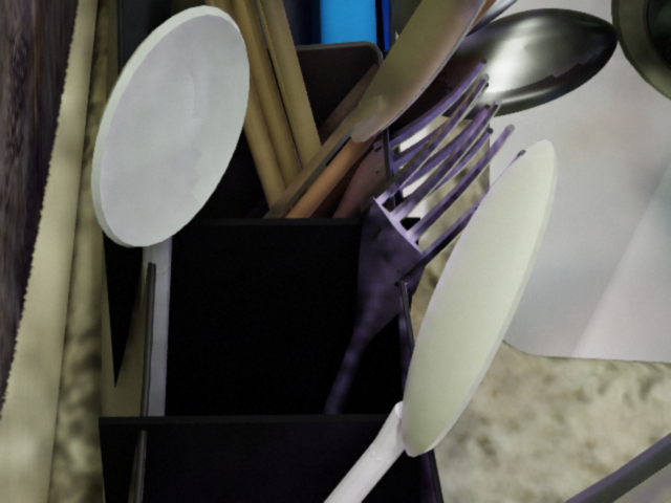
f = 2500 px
the point at (x=244, y=339) observed depth: 0.650 m
more distant of the pale utensil at (x=499, y=243) / the fork at (x=374, y=283): the fork
depth at the serving spoon at (x=406, y=82): 0.610 m
depth at the white spoon at (x=182, y=71): 0.565 m
camera range to the point at (x=459, y=459): 0.705 m
sensor-to-point at (x=393, y=148) distance: 0.621 m
